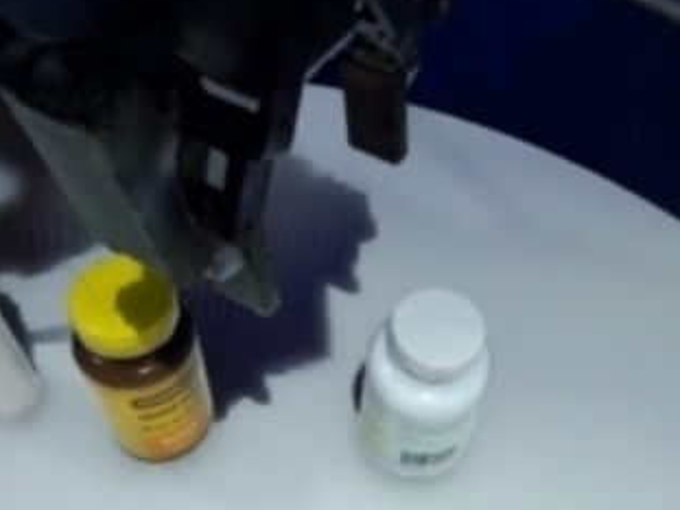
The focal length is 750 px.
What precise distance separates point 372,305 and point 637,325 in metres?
0.155

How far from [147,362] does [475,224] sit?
240mm

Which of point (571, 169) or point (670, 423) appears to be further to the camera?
point (571, 169)

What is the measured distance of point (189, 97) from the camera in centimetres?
19.0

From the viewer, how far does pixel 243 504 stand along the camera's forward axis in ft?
1.155

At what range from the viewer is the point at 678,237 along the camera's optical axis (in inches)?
18.44

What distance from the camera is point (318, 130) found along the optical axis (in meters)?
0.517

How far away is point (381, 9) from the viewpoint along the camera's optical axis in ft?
0.649

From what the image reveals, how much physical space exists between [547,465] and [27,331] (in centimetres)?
28.2

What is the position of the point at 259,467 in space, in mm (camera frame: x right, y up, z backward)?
(-39, -104, -364)

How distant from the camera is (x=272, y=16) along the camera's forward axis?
0.170 meters

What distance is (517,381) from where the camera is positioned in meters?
0.398

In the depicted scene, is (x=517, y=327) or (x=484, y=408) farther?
(x=517, y=327)

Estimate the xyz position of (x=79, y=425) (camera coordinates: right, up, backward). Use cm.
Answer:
(-12.8, -8.5, -37.5)

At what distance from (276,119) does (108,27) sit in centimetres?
4.2

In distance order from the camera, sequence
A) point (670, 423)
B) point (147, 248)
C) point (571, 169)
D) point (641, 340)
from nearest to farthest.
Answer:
point (147, 248) < point (670, 423) < point (641, 340) < point (571, 169)

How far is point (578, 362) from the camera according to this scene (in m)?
0.408

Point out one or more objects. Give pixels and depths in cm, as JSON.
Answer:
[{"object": "brown bottle", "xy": [165, 410], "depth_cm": 32.4}]
